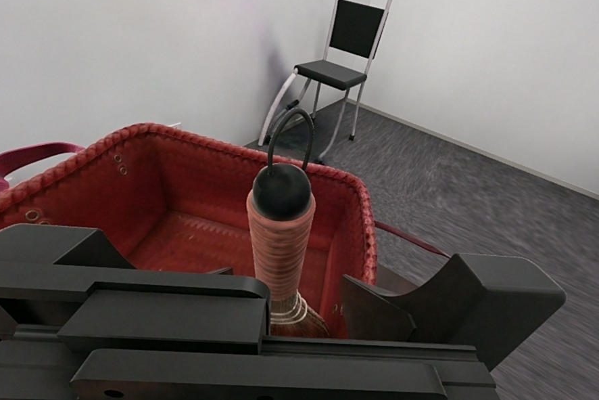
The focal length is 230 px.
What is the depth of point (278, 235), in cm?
8.7
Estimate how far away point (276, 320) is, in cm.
17.8
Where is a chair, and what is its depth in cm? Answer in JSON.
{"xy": [314, 72], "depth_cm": 172.5}
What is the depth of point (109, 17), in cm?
89.1
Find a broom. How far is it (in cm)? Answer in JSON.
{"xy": [280, 252], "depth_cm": 9.7}
